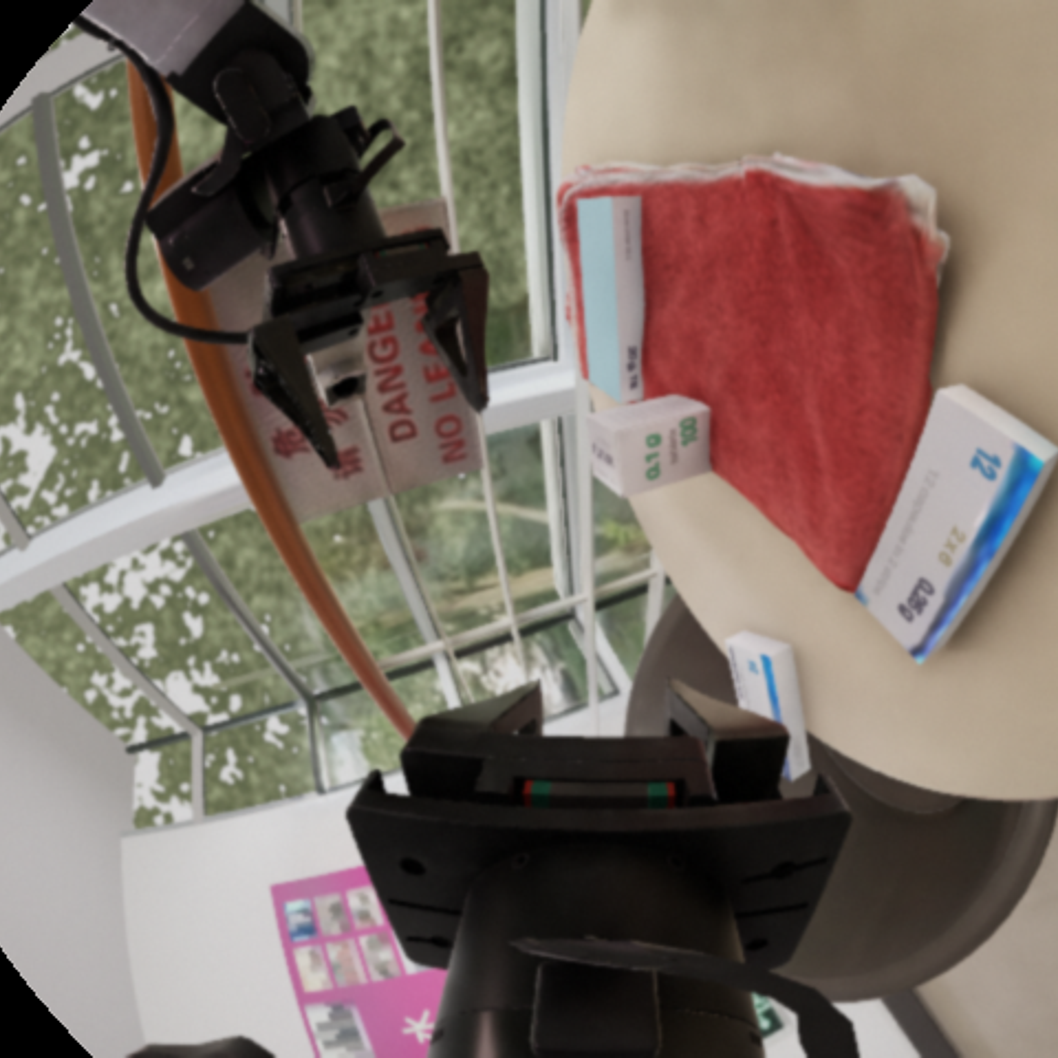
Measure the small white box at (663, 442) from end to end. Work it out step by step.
Real span ≈ 7.5 cm
Edges: (591, 459), (709, 432)
Span in the image = sqrt((709 - 591)^2 + (459 - 432)^2) = 121 px
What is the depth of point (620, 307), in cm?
33.1
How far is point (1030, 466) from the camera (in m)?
0.124
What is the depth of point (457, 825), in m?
0.079
